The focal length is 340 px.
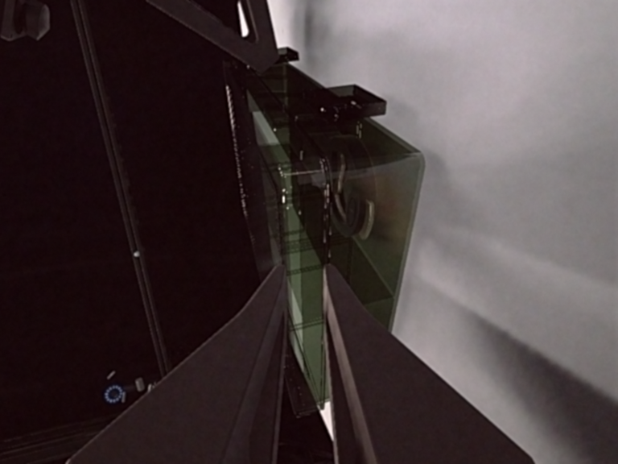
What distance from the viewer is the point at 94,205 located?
3.994 feet

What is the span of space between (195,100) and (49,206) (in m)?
0.640

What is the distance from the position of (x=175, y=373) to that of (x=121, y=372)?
1.657m

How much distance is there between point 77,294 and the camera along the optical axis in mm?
1278

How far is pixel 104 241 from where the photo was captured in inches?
49.70

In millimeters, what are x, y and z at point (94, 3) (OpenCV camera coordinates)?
(-673, -715, 1060)

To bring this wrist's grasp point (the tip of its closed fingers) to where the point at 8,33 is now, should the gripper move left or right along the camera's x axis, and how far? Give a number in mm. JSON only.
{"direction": "left", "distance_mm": 144}

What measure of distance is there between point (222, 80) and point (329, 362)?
1.294 meters

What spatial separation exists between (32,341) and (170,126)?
982 mm

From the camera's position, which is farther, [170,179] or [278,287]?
[170,179]

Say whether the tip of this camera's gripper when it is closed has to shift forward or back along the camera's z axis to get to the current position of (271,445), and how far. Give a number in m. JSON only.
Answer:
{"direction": "back", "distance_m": 0.029}

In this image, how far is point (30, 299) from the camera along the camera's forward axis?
4.096 feet

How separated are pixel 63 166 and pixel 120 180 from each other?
0.299 meters

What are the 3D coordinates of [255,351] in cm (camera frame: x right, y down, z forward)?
(-1.0, 2.2, 6.2)

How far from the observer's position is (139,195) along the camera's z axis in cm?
124.1

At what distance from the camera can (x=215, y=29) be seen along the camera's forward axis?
6.97 inches

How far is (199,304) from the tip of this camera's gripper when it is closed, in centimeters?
138.0

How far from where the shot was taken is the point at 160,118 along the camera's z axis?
117.8 cm

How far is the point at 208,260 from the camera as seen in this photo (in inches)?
53.01

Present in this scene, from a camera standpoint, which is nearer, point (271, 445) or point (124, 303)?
point (271, 445)

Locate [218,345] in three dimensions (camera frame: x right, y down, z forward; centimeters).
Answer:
(-1.7, 2.2, 6.4)

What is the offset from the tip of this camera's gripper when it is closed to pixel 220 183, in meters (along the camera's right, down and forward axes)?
(-0.333, -0.199, 1.158)

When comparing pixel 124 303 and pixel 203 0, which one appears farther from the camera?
pixel 124 303

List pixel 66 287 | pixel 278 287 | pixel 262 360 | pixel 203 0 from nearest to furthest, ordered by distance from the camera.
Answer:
1. pixel 262 360
2. pixel 278 287
3. pixel 203 0
4. pixel 66 287

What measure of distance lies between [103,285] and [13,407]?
0.625 metres

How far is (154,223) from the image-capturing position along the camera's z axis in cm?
126.6

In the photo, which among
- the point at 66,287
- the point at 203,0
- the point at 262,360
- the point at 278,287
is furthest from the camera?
the point at 66,287
